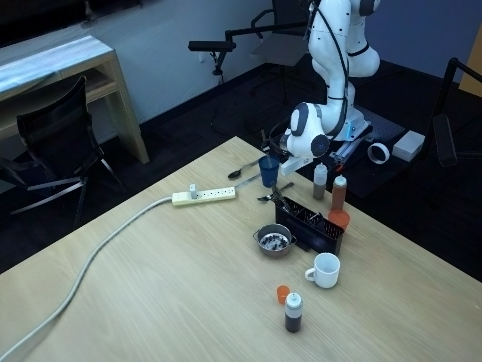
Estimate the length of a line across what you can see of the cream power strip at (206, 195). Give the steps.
Physical size ≈ 25.3 cm
Edges: (172, 200), (234, 192)
Size in pixels = √((234 - 172)² + (200 - 192)²) = 63 px
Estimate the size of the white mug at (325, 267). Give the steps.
Physical size ≈ 10.9 cm
Edges: (317, 284), (332, 254)
Size in pixels = √((332 - 317)² + (284 - 254)²) = 34 px
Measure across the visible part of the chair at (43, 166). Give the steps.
Physical size ≈ 59.3 cm
Edges: (6, 181), (98, 145)
Size in pixels = √((98 - 6)² + (181 - 145)²) = 99 px
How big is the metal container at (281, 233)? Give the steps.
Physical size ≈ 12.6 cm
Edges: (261, 227), (287, 252)
Size in pixels = √((287 - 261)² + (252 - 227)²) = 36 px
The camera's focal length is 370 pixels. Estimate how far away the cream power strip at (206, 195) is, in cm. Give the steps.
Depth = focal length × physical size / size in pixels = 370 × 25.3 / 63 = 148.6 cm
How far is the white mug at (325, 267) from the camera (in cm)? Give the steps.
Depth = focal length × physical size / size in pixels = 370 × 10.9 / 34 = 118.6 cm
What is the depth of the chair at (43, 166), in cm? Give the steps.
Depth = focal length × physical size / size in pixels = 370 × 59.3 / 99 = 221.6 cm
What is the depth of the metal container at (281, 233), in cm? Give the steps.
Depth = focal length × physical size / size in pixels = 370 × 12.6 / 36 = 129.5 cm
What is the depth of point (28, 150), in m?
1.90
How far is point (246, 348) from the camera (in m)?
1.07
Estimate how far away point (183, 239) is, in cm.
138.6
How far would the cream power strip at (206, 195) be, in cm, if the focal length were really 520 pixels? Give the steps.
Depth = focal length × physical size / size in pixels = 520 × 25.3 / 63 = 208.8 cm
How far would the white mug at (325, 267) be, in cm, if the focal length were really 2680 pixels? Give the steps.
Depth = focal length × physical size / size in pixels = 2680 × 10.9 / 34 = 859.2 cm
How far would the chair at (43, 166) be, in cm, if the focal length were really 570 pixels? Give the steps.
Depth = focal length × physical size / size in pixels = 570 × 59.3 / 99 = 341.4 cm
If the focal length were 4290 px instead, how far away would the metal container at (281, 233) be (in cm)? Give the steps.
Depth = focal length × physical size / size in pixels = 4290 × 12.6 / 36 = 1501.5 cm
